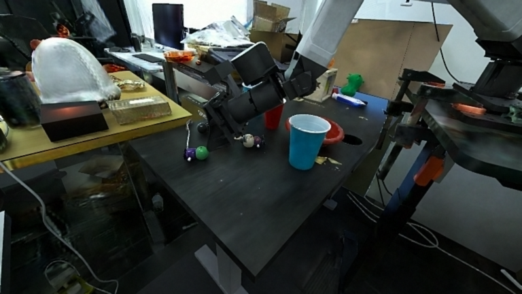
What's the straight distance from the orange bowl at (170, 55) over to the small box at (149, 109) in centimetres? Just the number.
71.5
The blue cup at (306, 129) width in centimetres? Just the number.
7.6
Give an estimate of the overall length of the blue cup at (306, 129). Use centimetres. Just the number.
13.5
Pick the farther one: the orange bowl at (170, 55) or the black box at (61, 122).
orange bowl
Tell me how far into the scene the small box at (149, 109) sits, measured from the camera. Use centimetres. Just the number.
60.6
